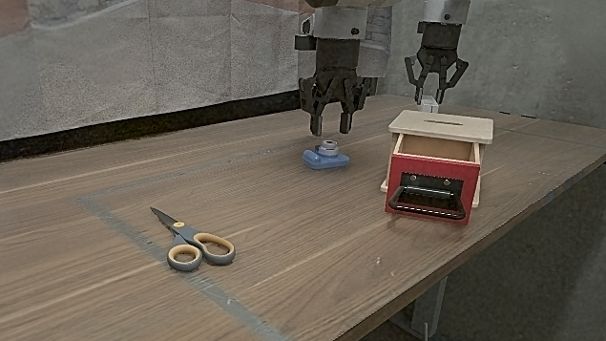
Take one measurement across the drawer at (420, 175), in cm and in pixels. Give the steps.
Real size ≈ 11.3 cm
Edge pixels: (390, 170), (475, 184)
Size in pixels = √((475 - 390)² + (184 - 170)²) = 86 px
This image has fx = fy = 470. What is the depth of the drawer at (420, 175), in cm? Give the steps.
Depth = focal length · real size / size in pixels = 470 · 11.3 / 86 = 61.8 cm
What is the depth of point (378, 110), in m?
1.417
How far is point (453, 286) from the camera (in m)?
1.692
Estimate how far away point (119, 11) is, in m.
0.913
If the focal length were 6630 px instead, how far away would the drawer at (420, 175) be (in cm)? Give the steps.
Depth = focal length · real size / size in pixels = 6630 · 11.3 / 86 = 871.2 cm
